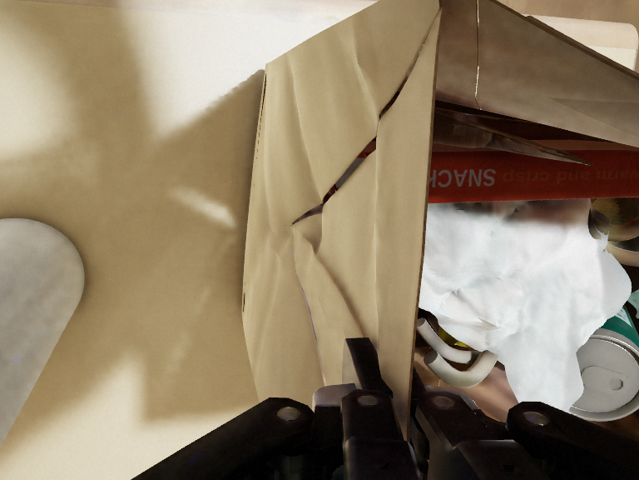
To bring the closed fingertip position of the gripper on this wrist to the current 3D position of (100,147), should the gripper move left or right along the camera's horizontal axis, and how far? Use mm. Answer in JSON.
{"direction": "left", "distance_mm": 202}

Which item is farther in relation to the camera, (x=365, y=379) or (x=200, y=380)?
(x=200, y=380)

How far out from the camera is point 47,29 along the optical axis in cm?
42.4

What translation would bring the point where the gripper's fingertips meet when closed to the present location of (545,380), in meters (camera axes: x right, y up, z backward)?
(0.103, -0.034, -0.126)

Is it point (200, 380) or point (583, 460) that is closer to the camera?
point (583, 460)

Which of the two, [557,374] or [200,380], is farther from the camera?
[200,380]

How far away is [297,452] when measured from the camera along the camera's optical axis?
0.369 feet

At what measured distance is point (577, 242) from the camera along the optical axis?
1.045 feet

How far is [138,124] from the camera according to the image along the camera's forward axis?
0.455 meters

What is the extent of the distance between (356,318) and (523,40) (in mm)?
108

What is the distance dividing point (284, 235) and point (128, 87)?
19.8 centimetres

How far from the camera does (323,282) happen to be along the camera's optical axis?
0.820 feet

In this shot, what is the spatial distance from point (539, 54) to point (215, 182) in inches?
15.21

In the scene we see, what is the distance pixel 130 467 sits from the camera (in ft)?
1.711

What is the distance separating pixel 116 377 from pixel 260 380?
0.693 feet

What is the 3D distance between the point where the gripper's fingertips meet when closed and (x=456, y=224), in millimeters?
140

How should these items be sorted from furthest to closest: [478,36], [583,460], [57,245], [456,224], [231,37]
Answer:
[231,37] → [57,245] → [456,224] → [478,36] → [583,460]

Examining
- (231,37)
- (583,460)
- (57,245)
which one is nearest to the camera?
(583,460)

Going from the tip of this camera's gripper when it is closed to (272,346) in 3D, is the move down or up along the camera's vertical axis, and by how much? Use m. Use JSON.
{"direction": "down", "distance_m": 0.027}

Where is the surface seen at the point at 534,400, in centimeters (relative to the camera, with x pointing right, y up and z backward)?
(11.2, -8.4, -29.2)

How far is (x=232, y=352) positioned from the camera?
1.706 feet

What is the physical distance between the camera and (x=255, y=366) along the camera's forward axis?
38.0 centimetres

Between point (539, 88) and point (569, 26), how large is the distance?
446 millimetres

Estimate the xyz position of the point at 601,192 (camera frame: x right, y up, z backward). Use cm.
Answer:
(14.9, 2.5, -29.8)

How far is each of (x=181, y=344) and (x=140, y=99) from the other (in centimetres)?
22.5

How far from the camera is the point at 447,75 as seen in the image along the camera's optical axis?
0.194 meters

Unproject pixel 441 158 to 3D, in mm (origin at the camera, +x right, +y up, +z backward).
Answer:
(59, 40, -270)
